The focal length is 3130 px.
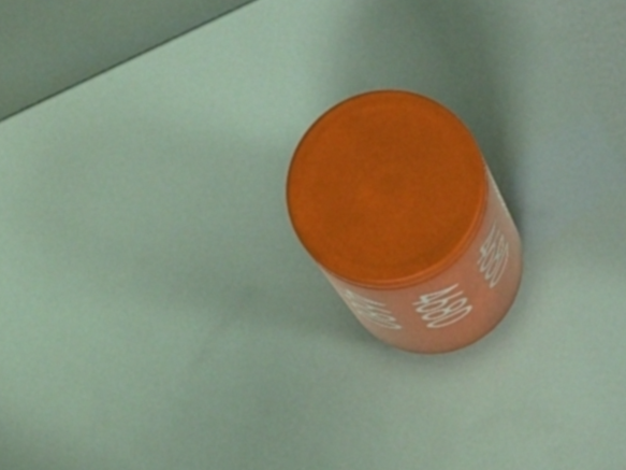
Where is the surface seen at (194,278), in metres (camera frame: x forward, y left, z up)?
(0.799, 0.030, -0.011)

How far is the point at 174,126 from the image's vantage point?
2.656ft

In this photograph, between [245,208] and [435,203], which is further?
[245,208]

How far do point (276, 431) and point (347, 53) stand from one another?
100 millimetres

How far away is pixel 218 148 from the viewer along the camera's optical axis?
31.73 inches

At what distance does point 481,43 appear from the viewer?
2.626ft

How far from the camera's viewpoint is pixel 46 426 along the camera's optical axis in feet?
2.613

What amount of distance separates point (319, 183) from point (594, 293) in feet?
0.321

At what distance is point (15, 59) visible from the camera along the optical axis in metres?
0.790

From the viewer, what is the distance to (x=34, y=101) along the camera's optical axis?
2.689 ft

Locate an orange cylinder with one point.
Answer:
[389, 188]

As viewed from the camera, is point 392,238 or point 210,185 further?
point 210,185

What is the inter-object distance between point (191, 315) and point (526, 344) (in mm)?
86

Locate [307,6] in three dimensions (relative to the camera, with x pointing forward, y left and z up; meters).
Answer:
(0.811, 0.001, 0.059)

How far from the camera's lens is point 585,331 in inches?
30.63

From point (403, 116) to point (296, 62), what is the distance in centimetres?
9.7

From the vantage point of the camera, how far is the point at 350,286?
71.8 cm
